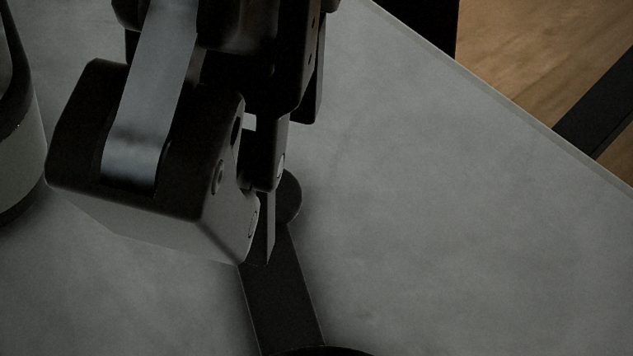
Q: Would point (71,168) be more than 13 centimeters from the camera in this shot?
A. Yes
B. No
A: A
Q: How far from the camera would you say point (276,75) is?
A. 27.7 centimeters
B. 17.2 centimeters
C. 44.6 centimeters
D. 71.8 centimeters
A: A
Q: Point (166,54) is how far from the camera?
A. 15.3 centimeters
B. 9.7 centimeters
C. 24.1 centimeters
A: C
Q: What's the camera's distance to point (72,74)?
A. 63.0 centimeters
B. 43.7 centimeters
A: B
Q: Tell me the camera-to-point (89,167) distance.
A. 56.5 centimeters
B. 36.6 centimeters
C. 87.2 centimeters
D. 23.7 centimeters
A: D
